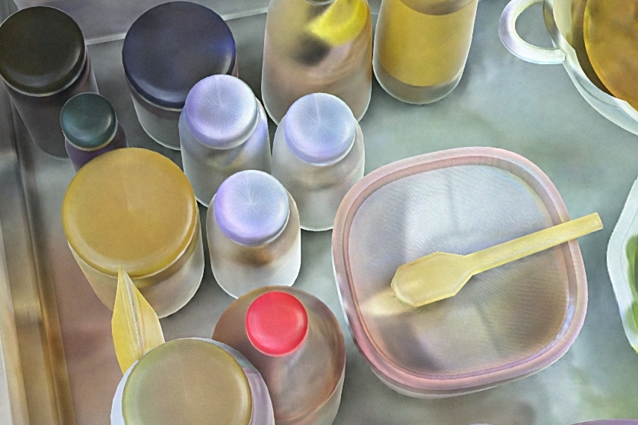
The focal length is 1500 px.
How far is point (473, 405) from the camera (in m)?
0.932
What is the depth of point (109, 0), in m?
0.960
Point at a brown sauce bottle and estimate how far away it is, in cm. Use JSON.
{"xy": [294, 326], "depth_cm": 76.3}
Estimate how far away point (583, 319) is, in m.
0.861
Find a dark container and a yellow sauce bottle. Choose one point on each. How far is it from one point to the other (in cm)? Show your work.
Dark container: at (29, 74), depth ≈ 86.7 cm
Yellow sauce bottle: at (438, 9), depth ≈ 86.4 cm
Offset in the image plane ≈ 23.9 cm
Depth offset = 86.7 - 86.4 = 0.3 cm
Straight-line distance = √(offset in the image plane² + depth offset²) = √(23.9² + 0.3²) = 23.9 cm
